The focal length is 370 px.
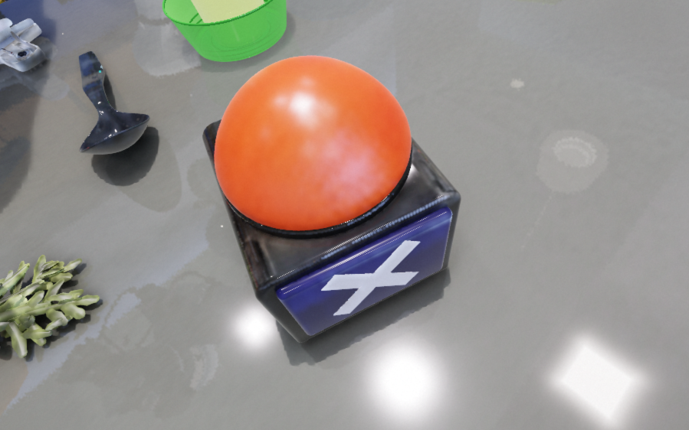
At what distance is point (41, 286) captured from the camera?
23.8 cm

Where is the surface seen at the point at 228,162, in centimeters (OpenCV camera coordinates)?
(-4.6, -2.1, 14.8)

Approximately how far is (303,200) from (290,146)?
0.067 ft

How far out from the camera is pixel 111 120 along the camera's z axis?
1.046 feet

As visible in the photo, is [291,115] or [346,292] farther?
[346,292]

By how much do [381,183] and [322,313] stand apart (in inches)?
2.77

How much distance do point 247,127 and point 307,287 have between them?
0.066m

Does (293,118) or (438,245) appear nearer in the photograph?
(293,118)

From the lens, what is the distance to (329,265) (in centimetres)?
15.1

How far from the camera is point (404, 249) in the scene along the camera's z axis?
0.161m

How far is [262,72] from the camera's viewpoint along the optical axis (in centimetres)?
15.0

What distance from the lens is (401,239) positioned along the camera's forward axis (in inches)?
6.08

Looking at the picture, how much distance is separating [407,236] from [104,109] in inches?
11.68

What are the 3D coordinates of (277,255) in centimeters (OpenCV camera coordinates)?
(-2.7, 1.6, 15.0)

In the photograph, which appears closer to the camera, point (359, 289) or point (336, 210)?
point (336, 210)

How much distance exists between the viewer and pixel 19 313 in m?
0.225

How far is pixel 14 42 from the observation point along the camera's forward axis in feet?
1.441
